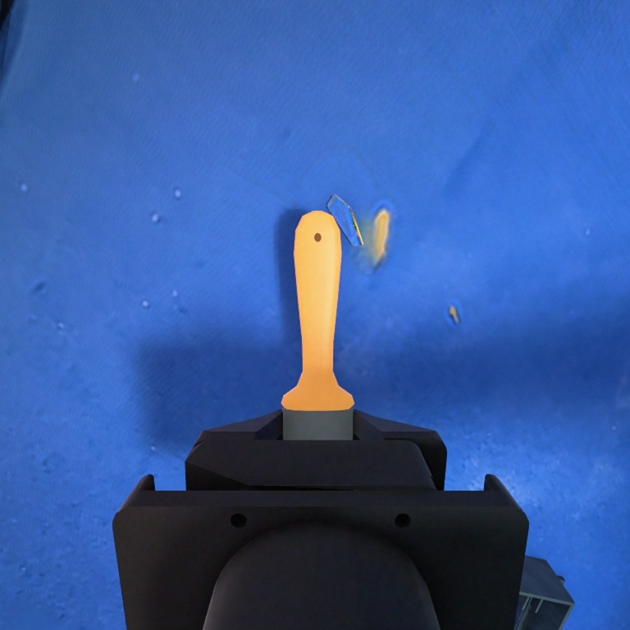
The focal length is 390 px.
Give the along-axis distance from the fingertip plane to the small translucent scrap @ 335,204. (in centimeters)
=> 2.0
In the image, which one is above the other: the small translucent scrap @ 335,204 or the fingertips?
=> the small translucent scrap @ 335,204
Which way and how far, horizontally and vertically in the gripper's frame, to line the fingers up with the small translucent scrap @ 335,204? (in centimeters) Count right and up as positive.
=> [0.9, 10.8]
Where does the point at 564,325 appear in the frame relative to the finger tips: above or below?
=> above
